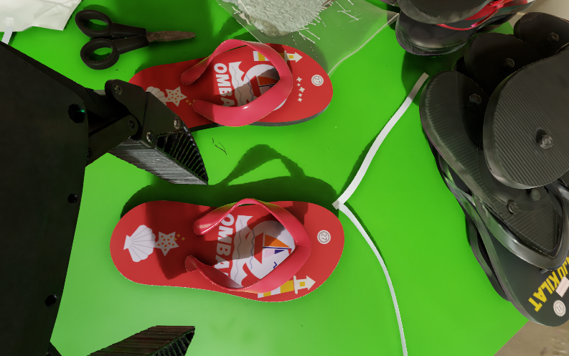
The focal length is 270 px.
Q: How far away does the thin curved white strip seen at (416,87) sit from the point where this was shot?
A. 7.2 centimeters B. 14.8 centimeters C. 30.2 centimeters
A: C
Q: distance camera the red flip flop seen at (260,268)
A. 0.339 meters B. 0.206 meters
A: B
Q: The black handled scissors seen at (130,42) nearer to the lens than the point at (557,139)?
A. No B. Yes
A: A
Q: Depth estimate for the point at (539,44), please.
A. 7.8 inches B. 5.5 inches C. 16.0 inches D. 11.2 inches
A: D
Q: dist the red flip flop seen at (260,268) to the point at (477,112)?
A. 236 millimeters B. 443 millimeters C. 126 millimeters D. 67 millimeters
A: A
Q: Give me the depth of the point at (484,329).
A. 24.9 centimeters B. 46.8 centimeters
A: A
